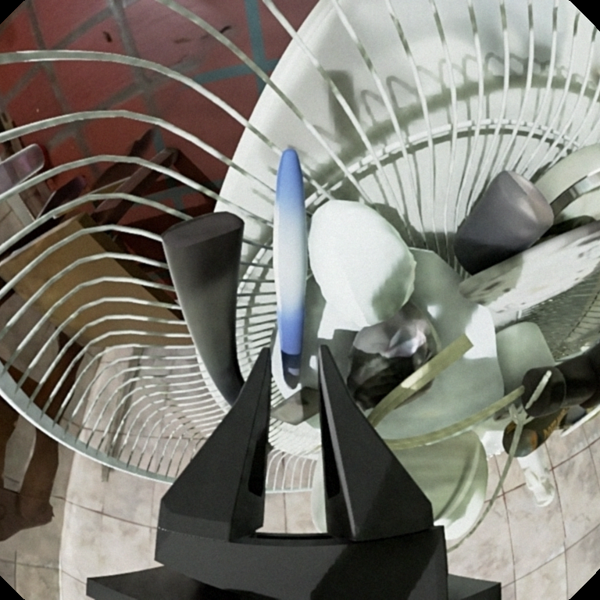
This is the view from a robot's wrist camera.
Operator: Measure the sideways offset of the point at (454, 33) from the jaws.
A. 2.1 inches to the left
B. 2.1 inches to the right
Robot: B
Operator: Ignoring left-right and up-down, how far ahead of the fingers along the gripper's pointing direction is the point at (454, 33)?
A. 1.3 inches
B. 0.6 inches
C. 0.9 inches
D. 2.1 inches
Robot: A
Operator: In the left-right direction, how far is the point at (379, 127) from the fingers?
A. 1.2 inches to the left
B. 1.2 inches to the right
Robot: B
Operator: Exercise: find the lateral displacement from the fingertips to the point at (569, 317).
A. 9.9 inches to the right
B. 9.9 inches to the left
Robot: A
